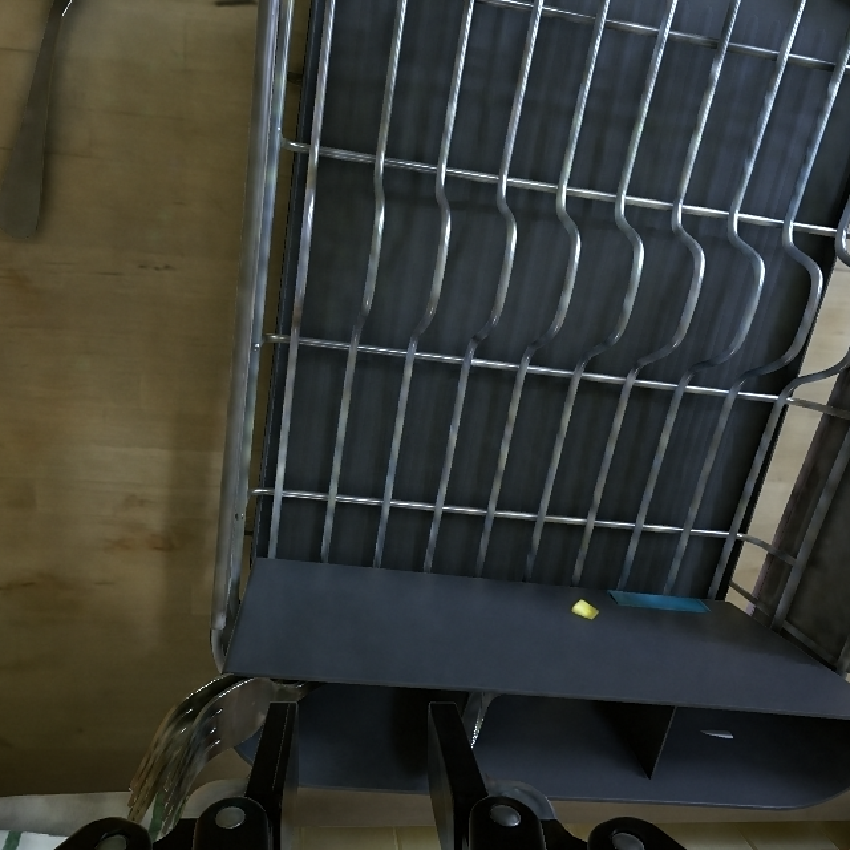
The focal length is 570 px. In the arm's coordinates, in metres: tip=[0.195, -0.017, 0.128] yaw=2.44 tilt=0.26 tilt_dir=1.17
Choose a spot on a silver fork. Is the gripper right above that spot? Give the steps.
Silver fork: pixel (246, 711)
Spot straight below the gripper: (329, 465)
Offset right in the picture ≈ -0.038 m
Offset up in the picture ≈ -0.056 m
Picture right, in the arm's axes = (cos(yaw), sin(yaw)) = (cos(2.44), sin(2.44)) = (-0.764, 0.645)
Picture up, in the arm's axes = (-sin(yaw), cos(yaw)) = (-0.645, -0.764)
Move = offset right × picture right + offset up × picture up = -0.038 × (-0.764, 0.645) + (-0.056) × (-0.645, -0.764) = (0.065, 0.018) m
Goal = tip + move = (0.195, -0.017) + (0.065, 0.018) = (0.260, 0.001) m
Length of the move = √(0.065² + 0.018²) = 0.067 m
Lined up (within 0.02 m)? 0.067 ≥ 0.02, so no
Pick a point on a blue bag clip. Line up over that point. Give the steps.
Blue bag clip: pixel (676, 602)
Spot straight below the gripper: (329, 465)
Offset right in the picture ≈ 0.202 m
Offset up in the picture ≈ -0.082 m
Picture right, in the arm's axes = (cos(yaw), sin(yaw)) = (cos(2.44), sin(2.44)) = (-0.764, 0.645)
Picture up, in the arm's axes = (-sin(yaw), cos(yaw)) = (-0.645, -0.764)
Move = offset right × picture right + offset up × picture up = 0.202 × (-0.764, 0.645) + (-0.082) × (-0.645, -0.764) = (-0.101, 0.193) m
Goal = tip + move = (0.195, -0.017) + (-0.101, 0.193) = (0.094, 0.176) m
Length of the move = √((-0.101)² + 0.193²) = 0.218 m
Lined up to begin with (within 0.02 m)? 0.218 ≥ 0.02, so no
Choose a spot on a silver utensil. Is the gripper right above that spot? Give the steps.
Silver utensil: pixel (31, 141)
Spot straight below the gripper: (329, 465)
Offset right in the picture ≈ -0.150 m
Offset up in the picture ≈ 0.173 m
Picture right, in the arm's axes = (cos(yaw), sin(yaw)) = (cos(2.44), sin(2.44)) = (-0.764, 0.645)
Picture up, in the arm's axes = (-sin(yaw), cos(yaw)) = (-0.645, -0.764)
Move = offset right × picture right + offset up × picture up = -0.150 × (-0.764, 0.645) + 0.173 × (-0.645, -0.764) = (0.003, -0.229) m
Goal = tip + move = (0.195, -0.017) + (0.003, -0.229) = (0.198, -0.246) m
Length of the move = √(0.003² + (-0.229)²) = 0.229 m
Lined up (within 0.02 m)? 0.229 ≥ 0.02, so no
